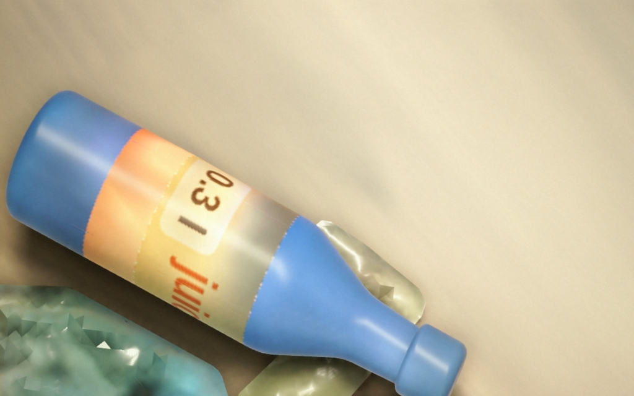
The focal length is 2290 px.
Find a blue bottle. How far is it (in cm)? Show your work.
Position in the image: (189, 262)
Endpoints: (21, 141), (457, 380)
Size in the image = √((457 − 21)² + (380 − 141)²) = 497 px
Actual size ≈ 11.8 cm
Distance = focal length × actual size ÷ size in the image = 2290 × 11.8 ÷ 497 = 54.4 cm
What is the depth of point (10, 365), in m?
0.55
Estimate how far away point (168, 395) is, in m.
0.55
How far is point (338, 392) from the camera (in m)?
0.56
